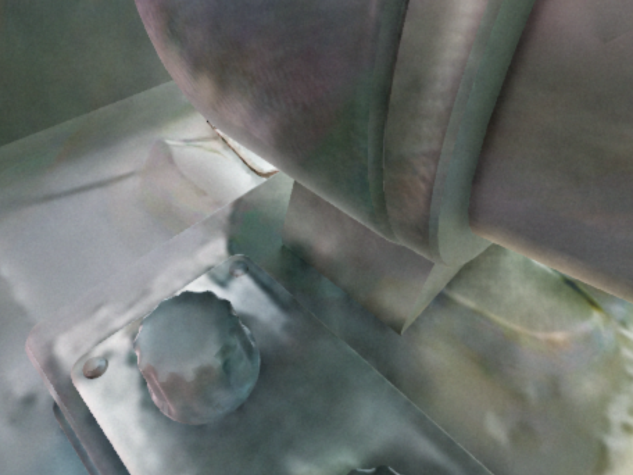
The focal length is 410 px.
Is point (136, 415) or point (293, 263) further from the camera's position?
point (293, 263)

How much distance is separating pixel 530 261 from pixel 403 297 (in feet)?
0.19

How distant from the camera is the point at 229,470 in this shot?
92mm

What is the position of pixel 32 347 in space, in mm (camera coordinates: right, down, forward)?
(-88, 35, 134)

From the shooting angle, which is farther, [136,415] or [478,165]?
[136,415]

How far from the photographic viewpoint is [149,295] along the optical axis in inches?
5.64

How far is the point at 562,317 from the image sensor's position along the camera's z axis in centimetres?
13.2

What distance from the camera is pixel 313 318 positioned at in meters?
0.12

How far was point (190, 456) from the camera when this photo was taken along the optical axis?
0.09 metres

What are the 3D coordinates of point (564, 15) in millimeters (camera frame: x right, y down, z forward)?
(26, -23, 41)

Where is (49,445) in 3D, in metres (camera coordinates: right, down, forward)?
(-0.104, 0.081, 0.168)

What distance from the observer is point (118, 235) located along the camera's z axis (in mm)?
239

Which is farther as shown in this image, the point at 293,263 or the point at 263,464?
the point at 293,263

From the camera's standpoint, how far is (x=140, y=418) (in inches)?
3.92

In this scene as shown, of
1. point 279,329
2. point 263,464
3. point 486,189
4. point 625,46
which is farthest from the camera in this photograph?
point 279,329

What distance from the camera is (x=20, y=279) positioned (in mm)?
221

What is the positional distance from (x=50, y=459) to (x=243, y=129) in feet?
0.52

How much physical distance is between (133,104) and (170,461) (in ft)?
1.00

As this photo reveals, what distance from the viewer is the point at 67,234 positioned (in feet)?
0.79

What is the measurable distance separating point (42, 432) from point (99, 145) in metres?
0.20

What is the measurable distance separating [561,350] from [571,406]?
0.02m

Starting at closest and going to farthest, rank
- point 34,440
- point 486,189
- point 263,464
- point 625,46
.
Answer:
point 625,46 → point 486,189 → point 263,464 → point 34,440

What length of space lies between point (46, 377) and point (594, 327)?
0.17 metres
